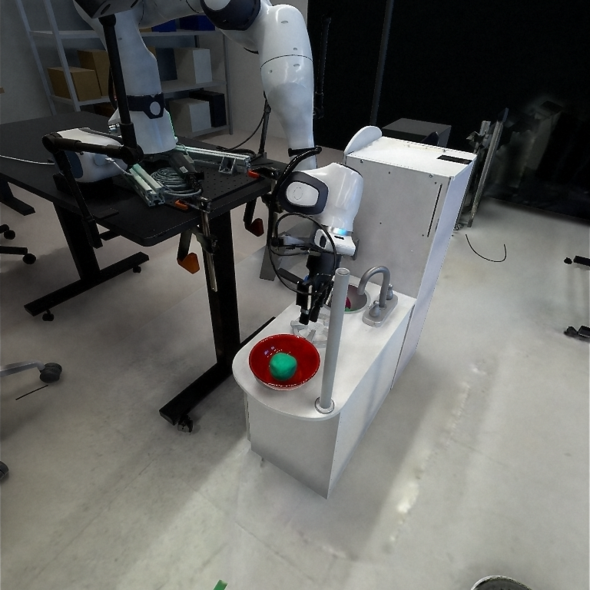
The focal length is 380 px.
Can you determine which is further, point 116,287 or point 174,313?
point 116,287

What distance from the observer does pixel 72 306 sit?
1.786 meters

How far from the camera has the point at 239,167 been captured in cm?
110.8

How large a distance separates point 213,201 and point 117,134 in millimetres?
378

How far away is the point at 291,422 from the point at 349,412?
0.529 feet

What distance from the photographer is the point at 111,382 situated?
1440 mm

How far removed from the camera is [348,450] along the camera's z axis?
1.135 m

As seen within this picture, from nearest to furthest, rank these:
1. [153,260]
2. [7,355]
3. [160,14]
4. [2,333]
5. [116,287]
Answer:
[160,14] → [7,355] → [2,333] → [116,287] → [153,260]

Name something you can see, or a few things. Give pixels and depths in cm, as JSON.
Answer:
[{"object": "desk chair wheel", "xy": [50, 370], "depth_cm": 139.7}, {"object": "green plushie", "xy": [286, 362], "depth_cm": 84.3}, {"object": "toy tap spout", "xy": [365, 280], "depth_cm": 101.7}]

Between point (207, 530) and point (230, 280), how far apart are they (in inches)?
27.81

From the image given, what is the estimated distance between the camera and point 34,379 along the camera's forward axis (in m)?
1.442

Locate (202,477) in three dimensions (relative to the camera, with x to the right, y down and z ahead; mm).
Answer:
(-279, 550, 1160)

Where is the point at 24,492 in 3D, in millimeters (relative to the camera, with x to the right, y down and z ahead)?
(-781, 570, 1112)

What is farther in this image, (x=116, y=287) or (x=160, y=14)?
(x=116, y=287)

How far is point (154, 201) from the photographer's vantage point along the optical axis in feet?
3.147

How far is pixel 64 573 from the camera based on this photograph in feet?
3.140

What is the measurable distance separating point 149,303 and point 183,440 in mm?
781

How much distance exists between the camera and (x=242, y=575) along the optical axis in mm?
963
